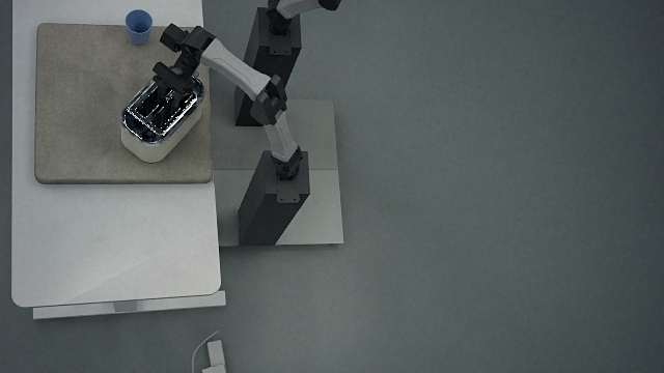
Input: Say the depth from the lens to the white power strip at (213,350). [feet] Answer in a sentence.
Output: In camera coordinates, the white power strip at (213,350) has a depth of 10.0 feet.
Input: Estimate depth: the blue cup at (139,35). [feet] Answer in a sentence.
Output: The range from the camera to the blue cup at (139,35) is 8.0 feet.
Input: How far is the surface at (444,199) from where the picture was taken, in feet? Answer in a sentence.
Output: The z-distance from the camera to the surface at (444,199) is 11.4 feet.
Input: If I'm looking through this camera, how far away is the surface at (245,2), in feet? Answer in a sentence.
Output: The camera is separated from the surface at (245,2) by 11.6 feet.
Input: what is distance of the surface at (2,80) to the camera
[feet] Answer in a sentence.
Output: From the lens, the surface at (2,80) is about 10.5 feet away.
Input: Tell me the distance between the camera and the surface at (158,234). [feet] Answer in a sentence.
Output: Along the camera's viewing axis, the surface at (158,234) is 7.9 feet out.
